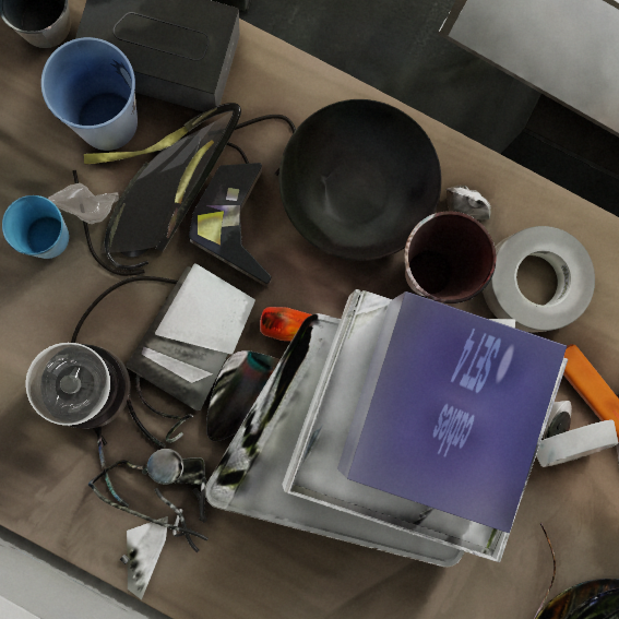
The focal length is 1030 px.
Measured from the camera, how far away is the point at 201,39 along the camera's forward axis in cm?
109.7

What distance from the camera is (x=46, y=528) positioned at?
1.120 m

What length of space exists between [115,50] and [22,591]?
539 mm

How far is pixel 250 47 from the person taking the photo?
46.54 inches

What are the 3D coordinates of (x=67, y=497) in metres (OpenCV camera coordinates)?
(-0.268, 0.208, 1.125)

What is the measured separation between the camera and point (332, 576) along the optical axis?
113.2cm

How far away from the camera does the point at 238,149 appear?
1.167 metres

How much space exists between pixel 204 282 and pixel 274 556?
313mm

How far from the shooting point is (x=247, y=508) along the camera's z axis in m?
1.071

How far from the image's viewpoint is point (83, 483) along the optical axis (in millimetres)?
1127

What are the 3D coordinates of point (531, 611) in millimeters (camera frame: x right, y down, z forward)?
(247, 337, 1141)

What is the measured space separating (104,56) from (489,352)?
1.633ft

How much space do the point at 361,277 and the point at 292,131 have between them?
0.184 m

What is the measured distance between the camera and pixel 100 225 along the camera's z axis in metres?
1.154
